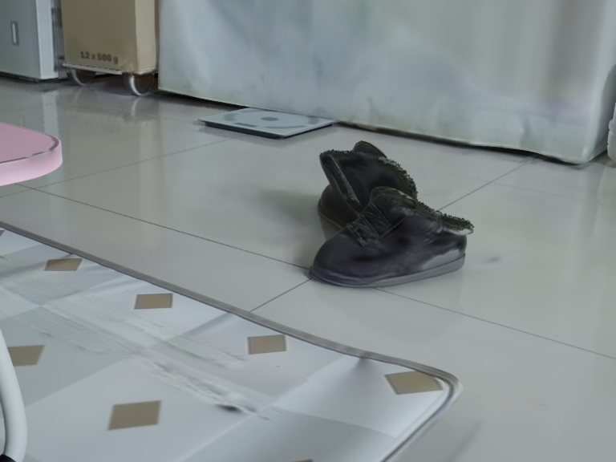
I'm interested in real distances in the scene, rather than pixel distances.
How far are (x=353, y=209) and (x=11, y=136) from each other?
678 mm

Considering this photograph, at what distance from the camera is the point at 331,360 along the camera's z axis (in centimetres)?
81.1

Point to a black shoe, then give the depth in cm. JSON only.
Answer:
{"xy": [414, 248], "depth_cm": 104.0}

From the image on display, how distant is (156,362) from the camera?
2.639ft

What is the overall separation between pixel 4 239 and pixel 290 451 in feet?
2.14

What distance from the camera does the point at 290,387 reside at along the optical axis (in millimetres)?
756

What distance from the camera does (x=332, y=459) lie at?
24.95 inches

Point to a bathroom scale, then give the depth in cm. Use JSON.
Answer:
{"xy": [234, 120], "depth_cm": 192.2}

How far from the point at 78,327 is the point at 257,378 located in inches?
8.92

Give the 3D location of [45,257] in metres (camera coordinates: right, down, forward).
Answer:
(-0.351, 0.036, 1.062)

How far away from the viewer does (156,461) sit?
2.095 ft

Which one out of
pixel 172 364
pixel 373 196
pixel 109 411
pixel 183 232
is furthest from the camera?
pixel 183 232

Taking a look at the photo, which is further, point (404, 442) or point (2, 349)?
point (404, 442)

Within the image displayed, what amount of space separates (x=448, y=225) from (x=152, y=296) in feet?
1.28

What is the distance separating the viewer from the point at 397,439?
0.66m

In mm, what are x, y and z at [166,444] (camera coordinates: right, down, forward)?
(-118, 178, 662)

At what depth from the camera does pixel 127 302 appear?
36.94 inches

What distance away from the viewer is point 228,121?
1.91m

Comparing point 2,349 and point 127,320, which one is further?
point 127,320
